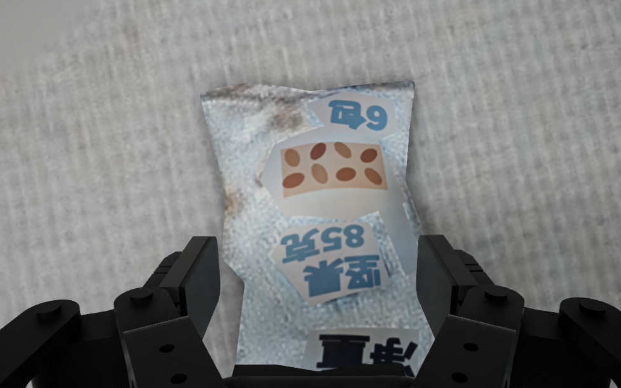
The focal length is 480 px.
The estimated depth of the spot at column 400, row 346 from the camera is 8.5 in.
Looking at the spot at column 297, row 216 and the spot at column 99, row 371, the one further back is the spot at column 297, row 216.
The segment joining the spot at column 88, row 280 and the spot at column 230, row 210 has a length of 3.4 in.
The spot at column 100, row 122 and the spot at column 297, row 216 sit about 4.7 in from each other.
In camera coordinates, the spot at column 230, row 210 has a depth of 9.3 in.
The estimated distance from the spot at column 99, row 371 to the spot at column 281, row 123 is 6.1 in.
